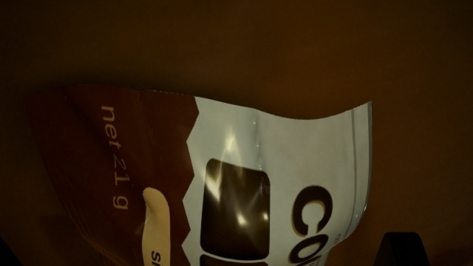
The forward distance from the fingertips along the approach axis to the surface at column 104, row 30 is 1.6 cm.
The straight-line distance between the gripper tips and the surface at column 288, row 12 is 5.2 cm.
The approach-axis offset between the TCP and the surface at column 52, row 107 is 0.6 cm.
